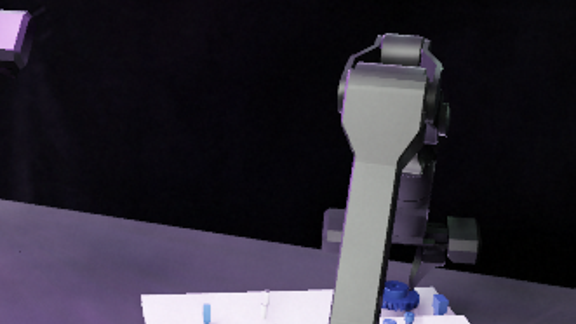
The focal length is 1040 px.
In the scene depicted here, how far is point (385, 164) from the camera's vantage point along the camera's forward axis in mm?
876

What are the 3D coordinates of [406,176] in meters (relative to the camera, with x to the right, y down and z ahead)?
(0.132, 0.017, 1.169)

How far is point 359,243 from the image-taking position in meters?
0.863

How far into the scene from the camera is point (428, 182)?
1.184m

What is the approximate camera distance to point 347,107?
886 millimetres

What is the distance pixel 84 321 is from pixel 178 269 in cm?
19.8

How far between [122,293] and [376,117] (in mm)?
556

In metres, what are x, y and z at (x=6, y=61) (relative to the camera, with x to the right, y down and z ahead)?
(-0.304, -0.108, 1.108)

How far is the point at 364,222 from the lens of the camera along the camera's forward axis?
2.844ft

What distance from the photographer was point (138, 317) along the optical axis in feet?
4.090

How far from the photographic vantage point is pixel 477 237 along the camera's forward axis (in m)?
1.227

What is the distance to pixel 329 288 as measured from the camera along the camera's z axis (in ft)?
4.478

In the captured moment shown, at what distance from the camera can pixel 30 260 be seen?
1.394 m

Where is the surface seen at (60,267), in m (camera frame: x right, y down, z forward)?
(-0.307, 0.142, 1.378)

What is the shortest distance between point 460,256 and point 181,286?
0.364 meters
